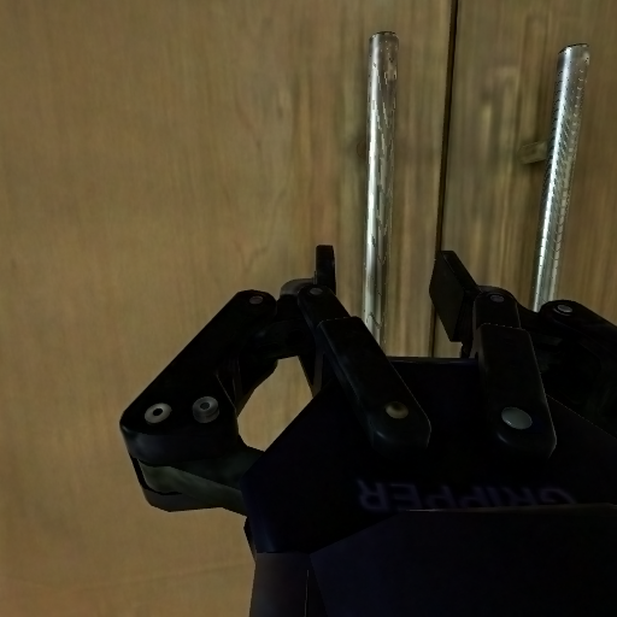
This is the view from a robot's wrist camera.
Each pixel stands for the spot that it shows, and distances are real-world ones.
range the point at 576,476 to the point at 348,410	4.4 cm
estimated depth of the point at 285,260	20.5 cm
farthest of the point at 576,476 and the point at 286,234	The point at 286,234
